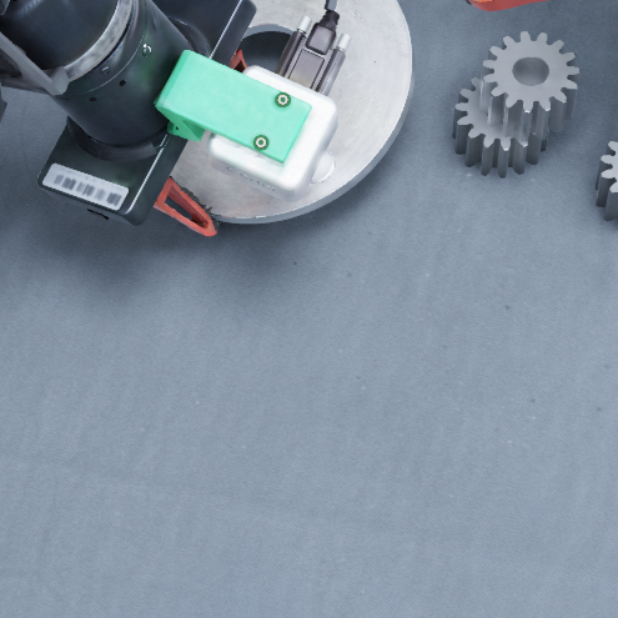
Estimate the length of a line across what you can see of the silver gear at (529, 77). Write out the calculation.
True size ≈ 4.4 cm
Opposite edges: (523, 142), (533, 41)
Size in pixels = √((533 - 523)² + (142 - 41)²) = 101 px
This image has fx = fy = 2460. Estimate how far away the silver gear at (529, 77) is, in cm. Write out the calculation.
Distance from the camera = focal length · true size / size in pixels = 2460 · 4.4 / 101 = 107.2 cm
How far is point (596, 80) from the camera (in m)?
1.126
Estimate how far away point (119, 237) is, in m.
1.117
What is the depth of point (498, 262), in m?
1.087
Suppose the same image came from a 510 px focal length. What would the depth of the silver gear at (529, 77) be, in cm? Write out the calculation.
Distance from the camera = focal length · true size / size in pixels = 510 · 4.4 / 101 = 22.2 cm
